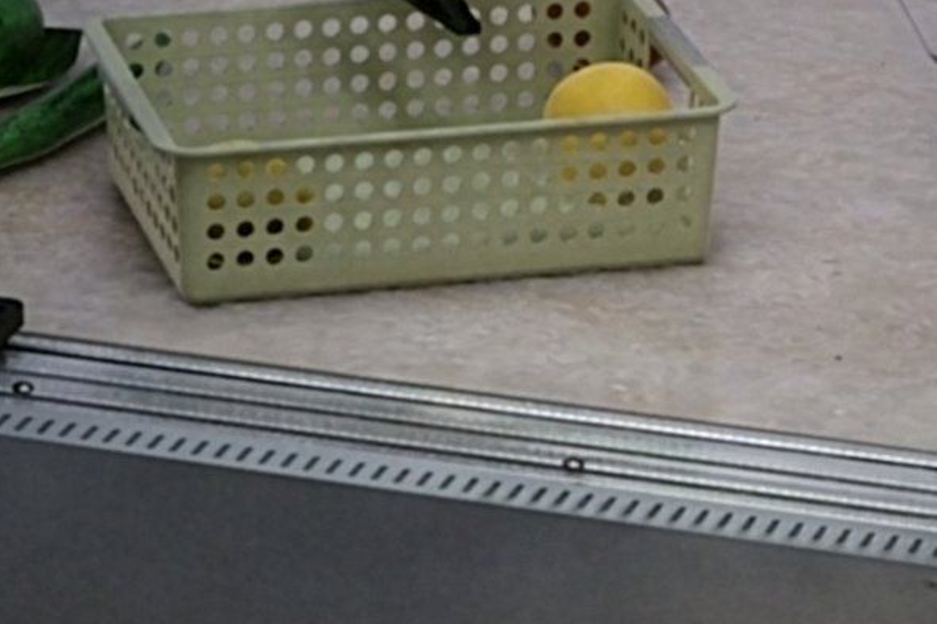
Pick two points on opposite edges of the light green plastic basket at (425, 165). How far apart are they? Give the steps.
True size ≈ 31.7 cm
Edge pixels: (109, 161), (720, 117)
Size in the image = √((720 − 109)² + (161 − 117)²) = 613 px
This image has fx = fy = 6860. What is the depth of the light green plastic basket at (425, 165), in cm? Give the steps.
Distance from the camera = focal length × true size / size in the image = 6860 × 31.7 / 613 = 354.8 cm
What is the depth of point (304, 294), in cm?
339.8
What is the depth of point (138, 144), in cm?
345.2
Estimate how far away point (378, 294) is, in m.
3.396
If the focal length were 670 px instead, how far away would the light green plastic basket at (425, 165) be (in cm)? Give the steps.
Distance from the camera = focal length × true size / size in the image = 670 × 31.7 / 613 = 34.6 cm
